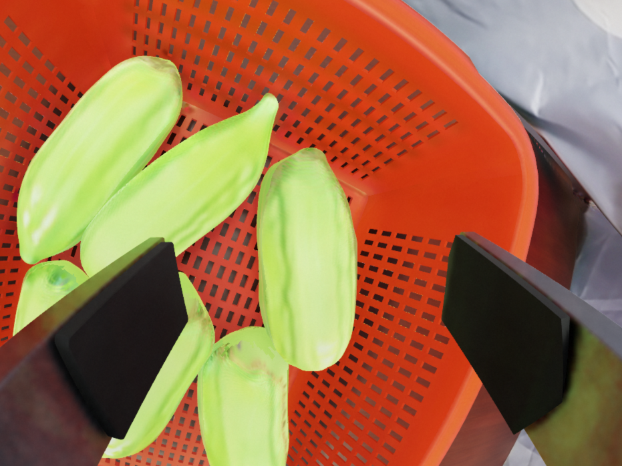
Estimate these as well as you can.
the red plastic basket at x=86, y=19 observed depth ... 94 mm.
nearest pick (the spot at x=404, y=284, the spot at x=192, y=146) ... The spot at x=192, y=146.
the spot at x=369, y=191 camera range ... 197 mm.
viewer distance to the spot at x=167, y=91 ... 119 mm.
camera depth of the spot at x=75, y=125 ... 99 mm.
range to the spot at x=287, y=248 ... 138 mm.
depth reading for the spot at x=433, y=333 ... 131 mm.
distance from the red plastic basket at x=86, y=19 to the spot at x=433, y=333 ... 227 mm.
